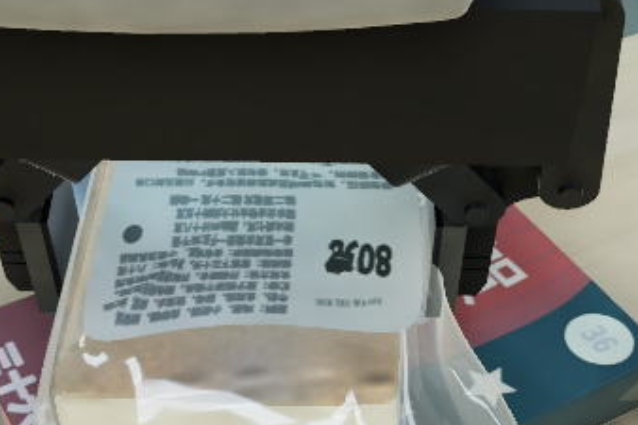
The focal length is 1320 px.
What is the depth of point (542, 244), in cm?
34.8
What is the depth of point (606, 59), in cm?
23.5
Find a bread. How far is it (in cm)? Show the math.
Pixel: (184, 397)
Endpoints: (41, 375), (500, 393)
Apparent size = √((500 − 41)² + (393 − 375)²) = 459 px
Actual size ≈ 8.8 cm
Distance from the camera = focal length × actual size ÷ apparent size = 1320 × 8.8 ÷ 459 = 25.3 cm
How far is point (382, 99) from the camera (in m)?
0.145
